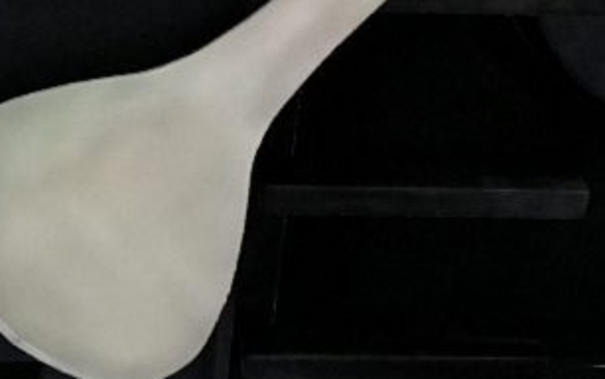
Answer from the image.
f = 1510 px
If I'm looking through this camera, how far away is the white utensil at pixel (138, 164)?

About 38.0 centimetres.

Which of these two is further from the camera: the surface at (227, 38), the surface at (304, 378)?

The surface at (304, 378).

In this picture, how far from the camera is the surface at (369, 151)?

About 44.6 centimetres.

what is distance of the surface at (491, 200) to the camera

About 39.6 centimetres.

